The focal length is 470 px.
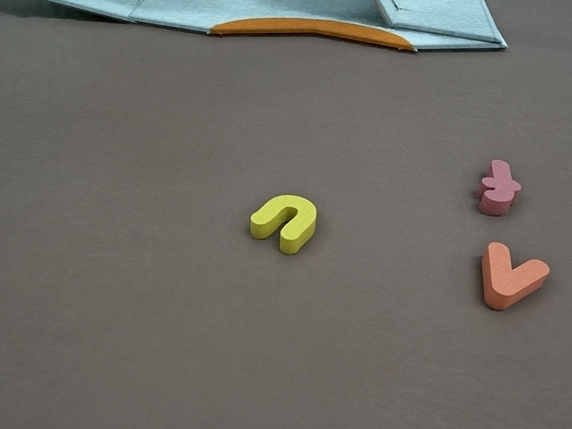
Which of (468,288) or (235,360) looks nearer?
(235,360)

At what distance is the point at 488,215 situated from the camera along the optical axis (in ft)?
0.671

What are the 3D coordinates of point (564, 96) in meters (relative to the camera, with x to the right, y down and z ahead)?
(0.177, -0.075, 0.296)

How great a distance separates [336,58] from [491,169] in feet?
0.506

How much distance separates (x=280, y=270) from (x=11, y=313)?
9.3 centimetres

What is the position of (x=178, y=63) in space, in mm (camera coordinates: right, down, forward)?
(-72, -101, 312)

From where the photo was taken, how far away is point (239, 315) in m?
0.160

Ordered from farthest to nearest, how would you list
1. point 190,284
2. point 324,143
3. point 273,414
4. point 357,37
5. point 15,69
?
point 357,37 → point 15,69 → point 324,143 → point 190,284 → point 273,414

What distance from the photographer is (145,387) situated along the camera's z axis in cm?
13.8

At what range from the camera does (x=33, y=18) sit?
1.202ft

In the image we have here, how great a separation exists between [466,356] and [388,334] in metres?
0.025

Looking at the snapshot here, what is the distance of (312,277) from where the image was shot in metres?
0.174

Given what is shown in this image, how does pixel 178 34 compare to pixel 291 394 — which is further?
pixel 178 34

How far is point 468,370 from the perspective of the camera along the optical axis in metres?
0.147

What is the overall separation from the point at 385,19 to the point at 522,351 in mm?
285

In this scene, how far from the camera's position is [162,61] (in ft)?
1.031

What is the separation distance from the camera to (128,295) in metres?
0.164
